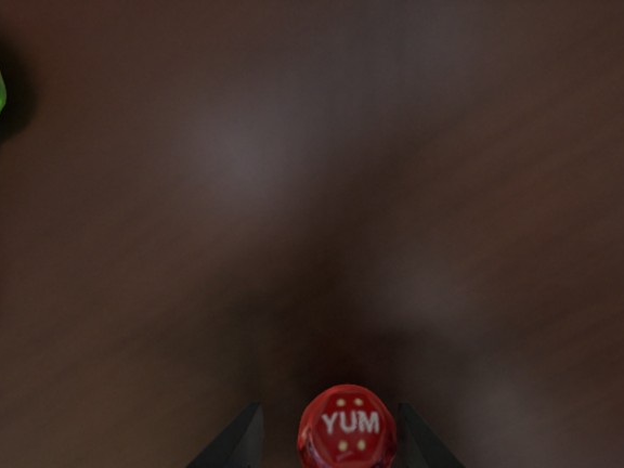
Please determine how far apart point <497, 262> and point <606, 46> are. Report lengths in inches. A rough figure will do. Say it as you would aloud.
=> two inches
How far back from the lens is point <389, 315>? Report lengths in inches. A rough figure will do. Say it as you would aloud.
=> four inches
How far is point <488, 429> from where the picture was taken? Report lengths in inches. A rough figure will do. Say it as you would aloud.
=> four inches
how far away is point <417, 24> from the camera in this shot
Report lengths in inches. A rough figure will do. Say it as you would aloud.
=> three inches
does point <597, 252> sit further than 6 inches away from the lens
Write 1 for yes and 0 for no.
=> 0
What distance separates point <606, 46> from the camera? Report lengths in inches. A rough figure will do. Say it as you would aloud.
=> three inches
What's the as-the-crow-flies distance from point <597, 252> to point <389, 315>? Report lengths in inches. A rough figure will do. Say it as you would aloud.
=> two inches
